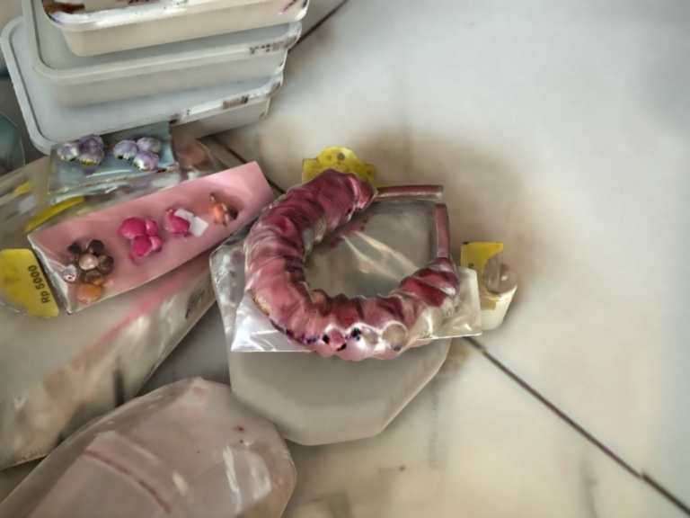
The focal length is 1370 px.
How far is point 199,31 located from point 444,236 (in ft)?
0.684

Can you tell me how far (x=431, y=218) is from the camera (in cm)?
90.5

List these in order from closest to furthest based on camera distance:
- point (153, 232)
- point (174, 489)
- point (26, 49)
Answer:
1. point (174, 489)
2. point (153, 232)
3. point (26, 49)

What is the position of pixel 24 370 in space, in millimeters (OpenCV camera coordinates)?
(-200, 70, 855)

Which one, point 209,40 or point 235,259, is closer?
point 235,259

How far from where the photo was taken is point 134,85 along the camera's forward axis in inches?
36.35

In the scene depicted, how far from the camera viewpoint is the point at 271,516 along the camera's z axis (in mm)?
826

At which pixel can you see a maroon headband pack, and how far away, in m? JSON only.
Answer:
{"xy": [346, 355], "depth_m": 0.809}

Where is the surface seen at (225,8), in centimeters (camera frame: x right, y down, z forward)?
(-7.7, -16.0, 87.5)

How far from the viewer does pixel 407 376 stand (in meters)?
0.842

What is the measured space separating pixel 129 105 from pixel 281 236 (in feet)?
0.610

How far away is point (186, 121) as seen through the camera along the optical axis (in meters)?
0.943

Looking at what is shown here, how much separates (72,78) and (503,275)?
31.0cm

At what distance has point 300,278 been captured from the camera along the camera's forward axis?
81.7cm

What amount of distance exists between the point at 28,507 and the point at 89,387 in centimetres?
9.1

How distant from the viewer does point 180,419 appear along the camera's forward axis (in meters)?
0.828

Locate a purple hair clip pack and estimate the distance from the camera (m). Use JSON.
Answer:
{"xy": [105, 150], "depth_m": 0.903}

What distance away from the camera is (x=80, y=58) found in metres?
0.895
